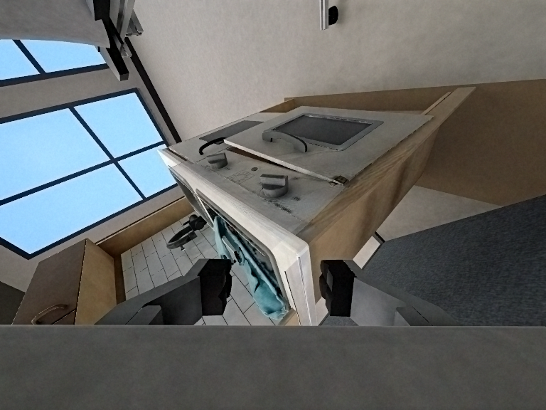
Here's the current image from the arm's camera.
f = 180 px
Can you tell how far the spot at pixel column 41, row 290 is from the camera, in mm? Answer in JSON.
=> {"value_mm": 417}
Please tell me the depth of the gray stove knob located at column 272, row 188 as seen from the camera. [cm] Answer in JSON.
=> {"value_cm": 24.0}
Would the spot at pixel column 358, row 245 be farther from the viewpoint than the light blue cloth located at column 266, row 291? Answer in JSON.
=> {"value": true}
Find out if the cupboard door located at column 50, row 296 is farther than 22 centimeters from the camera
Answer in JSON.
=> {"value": true}
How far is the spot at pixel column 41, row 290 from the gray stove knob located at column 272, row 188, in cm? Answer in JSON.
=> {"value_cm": 61.9}
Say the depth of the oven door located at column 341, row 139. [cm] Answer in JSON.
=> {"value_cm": 34.8}
